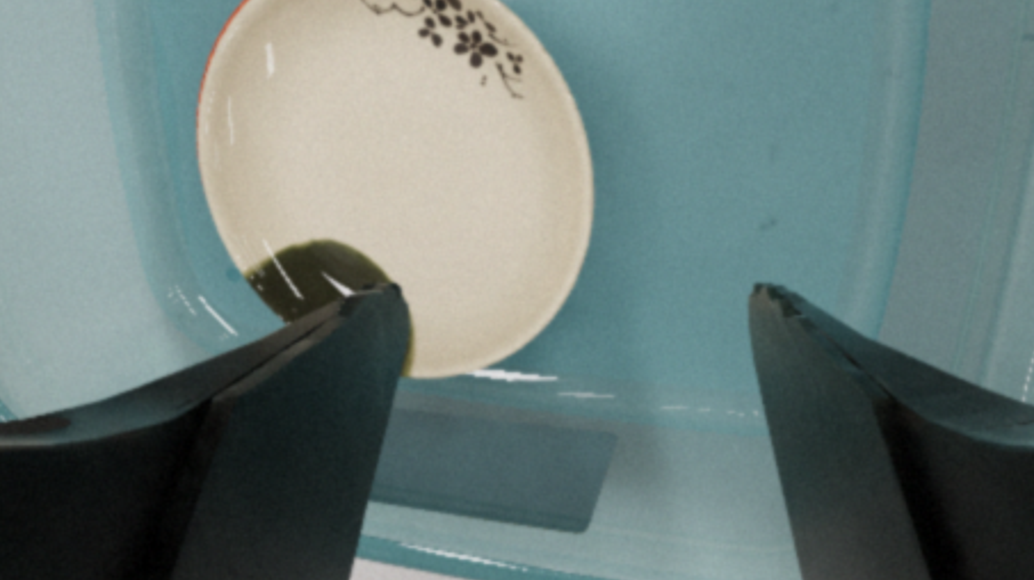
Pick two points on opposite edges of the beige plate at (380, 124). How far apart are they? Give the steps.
Actual size ≈ 14.8 cm
Edges: (208, 72), (586, 246)
Size in pixels = sqrt((586 - 208)^2 + (246 - 72)^2) = 416 px
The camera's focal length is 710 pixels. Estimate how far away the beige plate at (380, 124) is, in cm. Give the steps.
Distance = focal length * actual size / size in pixels = 710 * 14.8 / 416 = 25.3 cm
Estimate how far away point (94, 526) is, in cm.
6.8
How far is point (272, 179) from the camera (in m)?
0.27
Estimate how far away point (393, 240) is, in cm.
26.7
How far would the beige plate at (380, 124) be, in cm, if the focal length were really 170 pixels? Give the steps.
Distance = focal length * actual size / size in pixels = 170 * 14.8 / 416 = 6.0 cm
